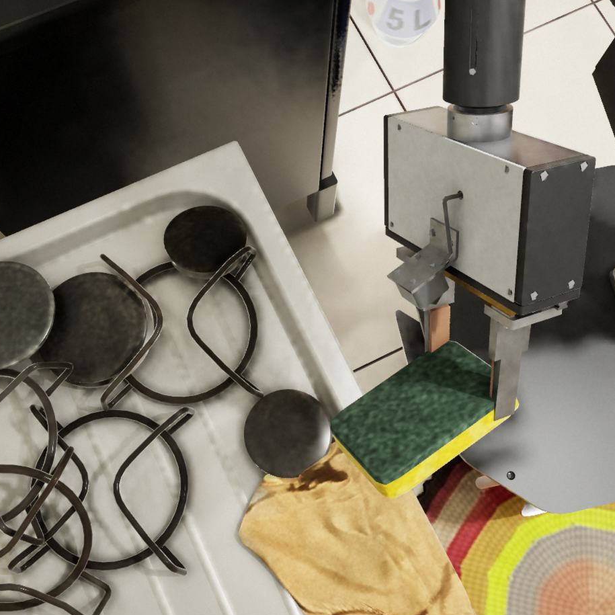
Estimate the distance that separates the black burner cap at (215,233) and the big clear bottle at (411,1). I need it in centimeters. Leave out the unit.
104.3

Estimate the distance that separates the spot at pixel (82,294) and the pan support at (165,558). I need it in centimeters. Leave out the unit.
24.5

Estimate the distance that separates the spot at pixel (462,308) and the spot at pixel (345,198). I need it in centimeters. Leave out the unit.
47.8

Estimate the distance that separates the spot at pixel (583,386) and the spot at pixel (551,463). I need it in centimeters. Leave out the unit.
13.2

Estimate the distance that separates the spot at pixel (17,314) and the spot at pixel (139,539). I need it in centimeters. Leave out the unit.
22.3

At what distance from the camera does the black burner cap at (215,233) appear (centimeters)? Leave out the unit.
74.8

Need to know the nearer one: the big clear bottle at (411,1) or the spot at pixel (551,463).
spot at pixel (551,463)

